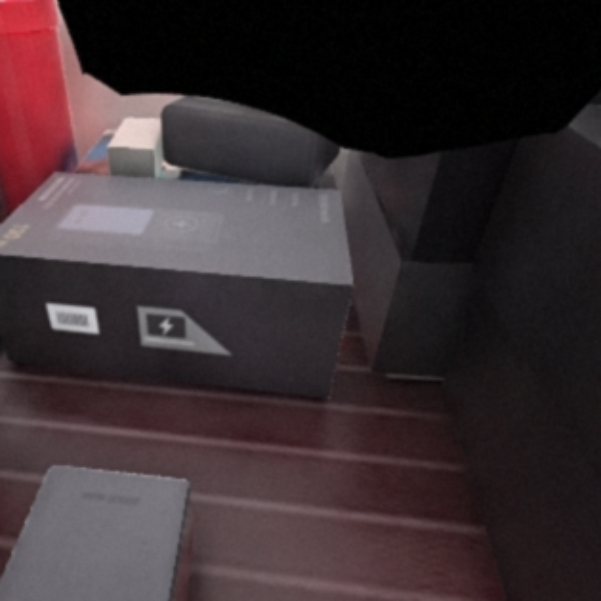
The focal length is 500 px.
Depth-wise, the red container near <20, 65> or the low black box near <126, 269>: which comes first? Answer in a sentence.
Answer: Of the low black box near <126, 269> and the red container near <20, 65>, the one nearer the lens is the low black box.
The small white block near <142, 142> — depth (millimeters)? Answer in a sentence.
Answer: The small white block near <142, 142> appears at a camera distance of 306 mm.
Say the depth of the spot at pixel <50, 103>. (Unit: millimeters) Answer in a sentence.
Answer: The distance between the lens and the spot at pixel <50, 103> is 308 mm.
